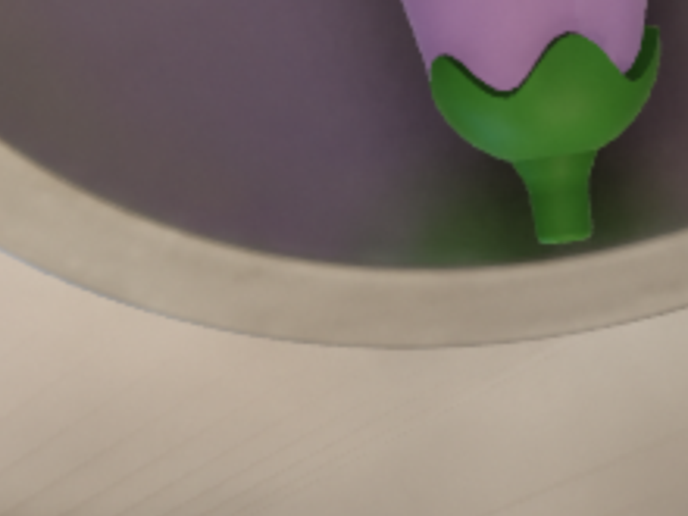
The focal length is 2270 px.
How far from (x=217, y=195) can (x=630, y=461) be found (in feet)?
0.196

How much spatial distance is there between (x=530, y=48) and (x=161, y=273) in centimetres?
4.4

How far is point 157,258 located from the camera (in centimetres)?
23.1

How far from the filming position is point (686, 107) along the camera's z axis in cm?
25.0

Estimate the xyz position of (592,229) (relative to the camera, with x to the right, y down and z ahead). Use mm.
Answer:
(26, -3, 243)

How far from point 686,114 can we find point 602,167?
1.1cm

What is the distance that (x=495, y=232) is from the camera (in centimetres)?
24.3

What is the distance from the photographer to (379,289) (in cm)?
23.9

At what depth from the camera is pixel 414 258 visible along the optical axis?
0.239 m

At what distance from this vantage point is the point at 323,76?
25.1cm

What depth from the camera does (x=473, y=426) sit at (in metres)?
0.254

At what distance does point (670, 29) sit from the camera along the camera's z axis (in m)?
0.255

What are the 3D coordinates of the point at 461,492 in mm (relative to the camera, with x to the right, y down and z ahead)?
(13, 27, 260)

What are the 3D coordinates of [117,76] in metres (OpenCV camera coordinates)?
(-0.024, -0.019, 0.238)

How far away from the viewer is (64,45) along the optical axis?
9.25 inches
